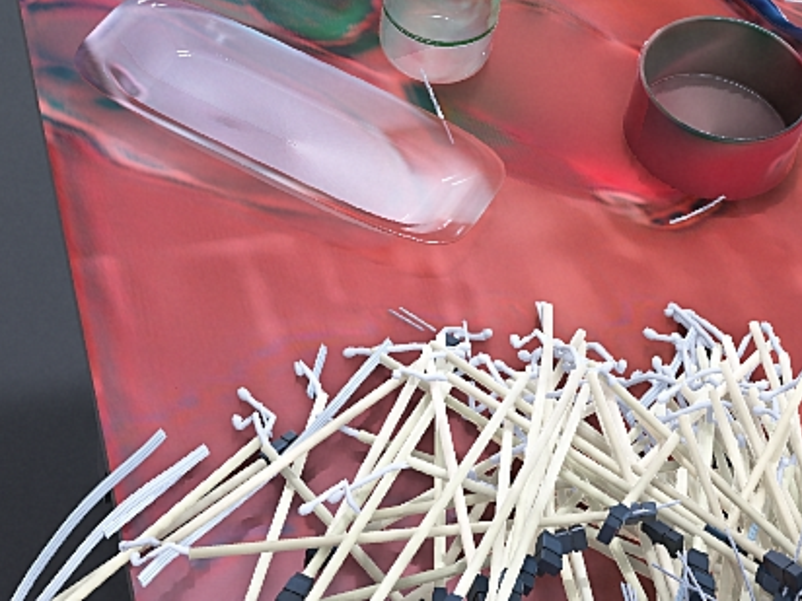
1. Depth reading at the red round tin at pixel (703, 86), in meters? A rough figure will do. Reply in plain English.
The depth is 1.3m.
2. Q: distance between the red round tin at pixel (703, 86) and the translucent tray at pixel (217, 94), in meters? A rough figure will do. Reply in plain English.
About 0.3m apart.
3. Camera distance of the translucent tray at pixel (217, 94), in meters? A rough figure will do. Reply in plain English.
1.3m from the camera.
